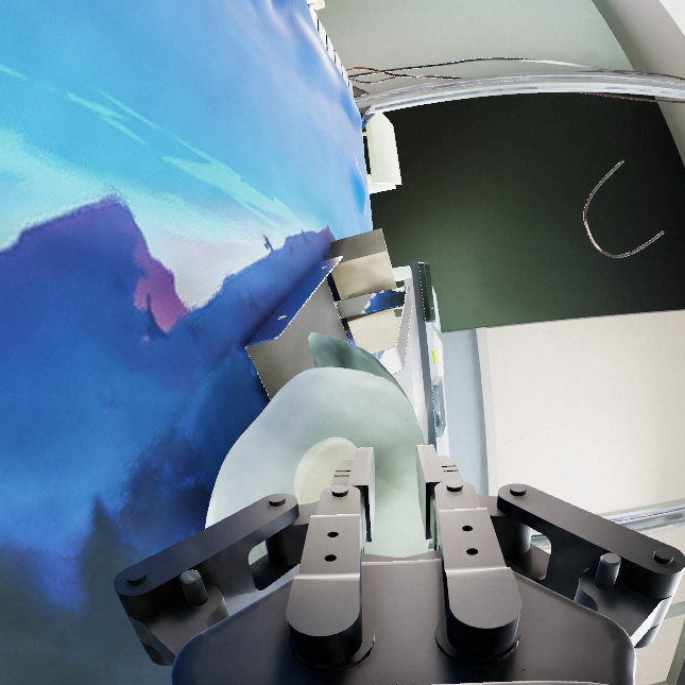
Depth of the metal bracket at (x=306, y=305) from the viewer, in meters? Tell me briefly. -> Estimated at 0.332 m.
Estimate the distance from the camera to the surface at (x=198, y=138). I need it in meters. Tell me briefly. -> Around 0.203 m.
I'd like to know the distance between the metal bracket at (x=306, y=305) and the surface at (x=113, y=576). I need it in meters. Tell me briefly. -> Around 0.257 m, point to point.
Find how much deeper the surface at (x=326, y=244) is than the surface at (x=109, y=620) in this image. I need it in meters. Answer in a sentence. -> The surface at (x=326, y=244) is 0.305 m farther back.
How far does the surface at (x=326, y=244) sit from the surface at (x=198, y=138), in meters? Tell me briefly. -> Best guess: 0.218 m.
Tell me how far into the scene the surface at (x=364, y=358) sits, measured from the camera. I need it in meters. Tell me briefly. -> About 0.199 m from the camera.
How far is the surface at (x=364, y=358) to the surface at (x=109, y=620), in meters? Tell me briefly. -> About 0.170 m apart.
